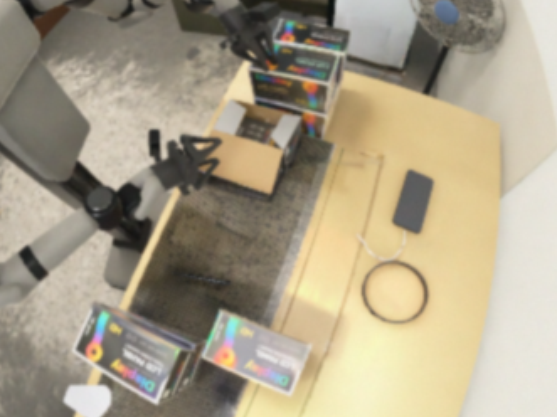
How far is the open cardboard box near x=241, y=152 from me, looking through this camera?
28.6 inches
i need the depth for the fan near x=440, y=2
37.6 inches
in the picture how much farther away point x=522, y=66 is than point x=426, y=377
5.6 inches
